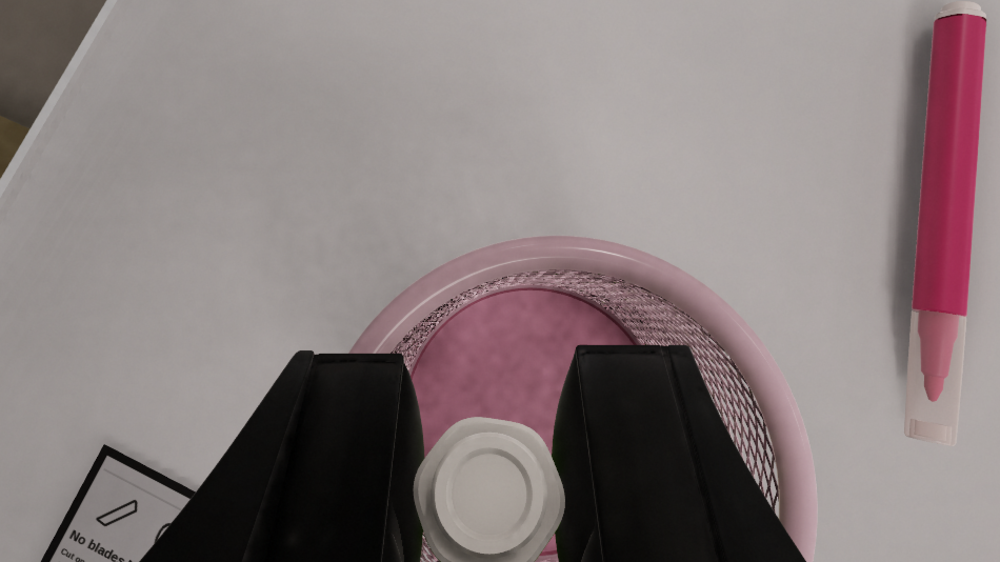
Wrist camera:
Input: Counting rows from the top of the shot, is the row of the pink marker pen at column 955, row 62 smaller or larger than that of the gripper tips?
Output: smaller
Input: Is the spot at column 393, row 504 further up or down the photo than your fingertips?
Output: down
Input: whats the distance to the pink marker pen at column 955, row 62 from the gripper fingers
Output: 20.8 centimeters
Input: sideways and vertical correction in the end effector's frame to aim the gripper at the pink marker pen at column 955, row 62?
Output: right: 13.9 centimeters, down: 1.3 centimeters
